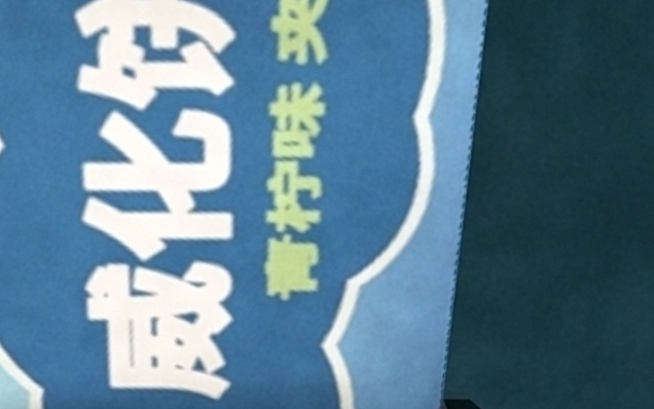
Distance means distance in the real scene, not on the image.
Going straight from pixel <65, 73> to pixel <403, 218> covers 4 cm.
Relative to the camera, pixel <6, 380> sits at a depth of 12 cm.
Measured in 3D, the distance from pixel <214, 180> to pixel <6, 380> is 3 cm.
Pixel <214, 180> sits 11 cm from the camera.
